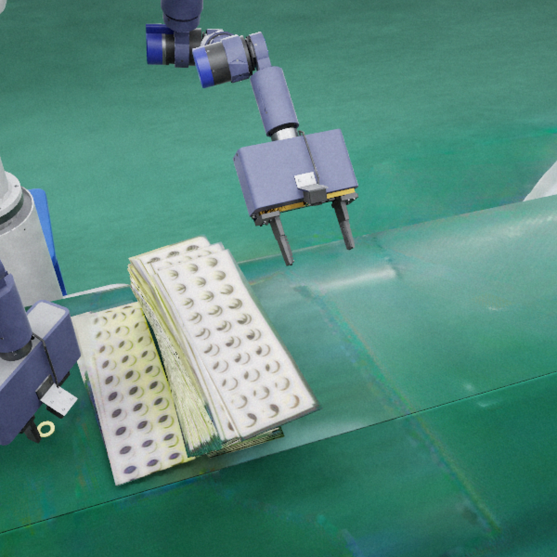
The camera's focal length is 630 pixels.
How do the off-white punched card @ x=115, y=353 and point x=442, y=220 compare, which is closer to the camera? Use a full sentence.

Of the two, the off-white punched card @ x=115, y=353 and point x=442, y=220, the one nearest the camera is the off-white punched card @ x=115, y=353.

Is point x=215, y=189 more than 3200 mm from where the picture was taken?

No.

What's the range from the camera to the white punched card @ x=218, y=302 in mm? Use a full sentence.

The photo places the white punched card @ x=218, y=302 at a depth of 837 mm.

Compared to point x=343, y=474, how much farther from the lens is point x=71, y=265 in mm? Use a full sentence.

The additional distance from the camera to point x=71, y=265, beyond point x=343, y=474, is 1289 mm.

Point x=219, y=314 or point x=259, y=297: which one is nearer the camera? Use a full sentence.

Of the two, point x=219, y=314 and point x=259, y=297, the one nearest the camera is point x=219, y=314.

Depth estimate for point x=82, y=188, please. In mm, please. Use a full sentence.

The z-distance from the camera to point x=82, y=188 is 2397 mm.

